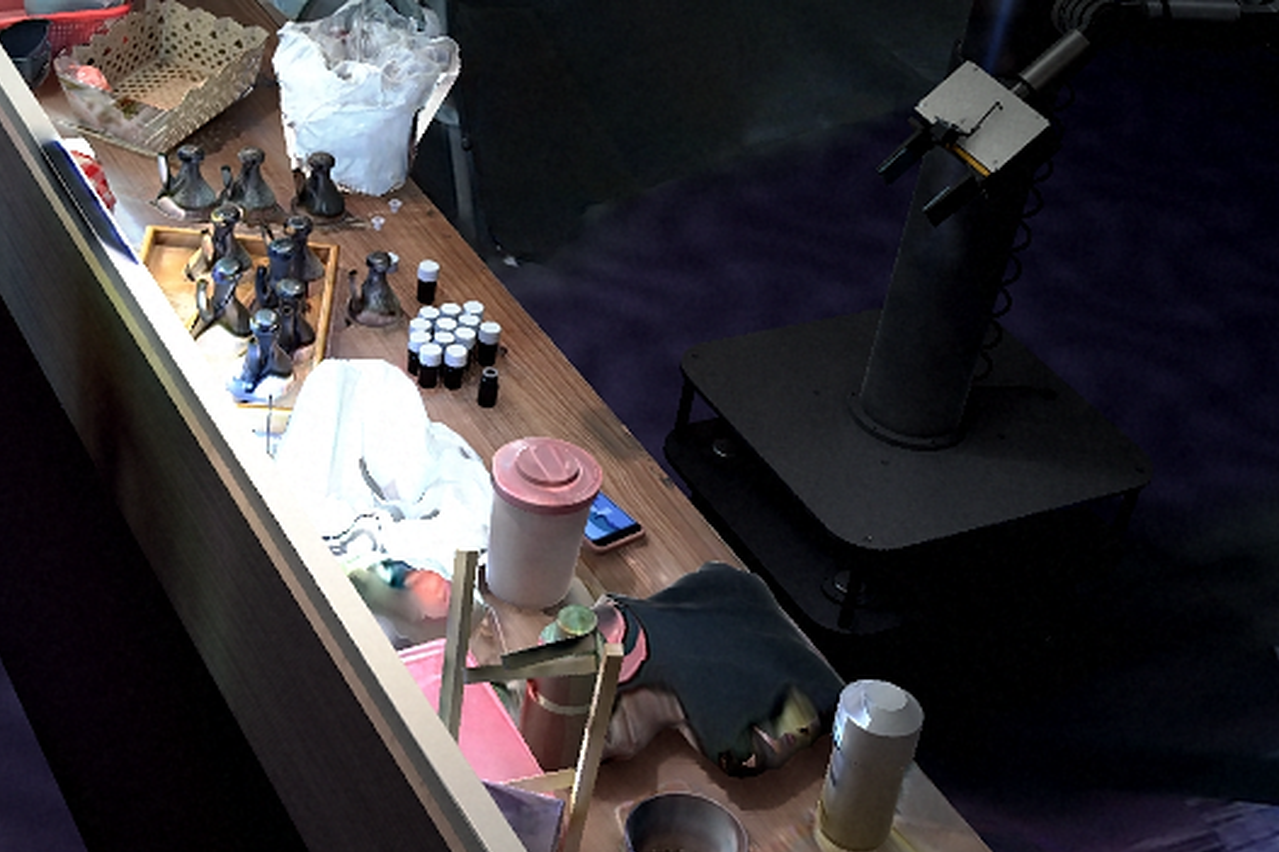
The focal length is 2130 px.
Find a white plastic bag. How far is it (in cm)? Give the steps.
Position in the image: (372, 54)
Edge pixels: (281, 98), (444, 98)
Span in pixels = 444 - 281 = 163 px
Actual span: about 24.0 cm
Depth = focal length * actual span / span in pixels = 2130 * 24.0 / 163 = 313.6 cm
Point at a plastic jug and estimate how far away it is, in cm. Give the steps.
Position in the image: (520, 576)
Edge pixels: (488, 546), (577, 560)
Span in pixels = sqrt((577 - 488)^2 + (560 - 546)^2) = 90 px
Actual span: about 9.6 cm
Depth = focal length * actual span / span in pixels = 2130 * 9.6 / 90 = 227.2 cm
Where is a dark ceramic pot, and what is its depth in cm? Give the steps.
Position in the image: (243, 192)
Edge pixels: (247, 145), (247, 217)
Span in pixels = 217 - 145 = 72 px
Actual span: about 9.6 cm
Depth = focal length * actual span / span in pixels = 2130 * 9.6 / 72 = 284.0 cm
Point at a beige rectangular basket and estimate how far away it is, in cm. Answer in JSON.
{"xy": [137, 57], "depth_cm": 315.6}
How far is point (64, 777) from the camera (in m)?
2.96
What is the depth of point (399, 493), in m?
2.42
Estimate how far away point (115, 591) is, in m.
2.53
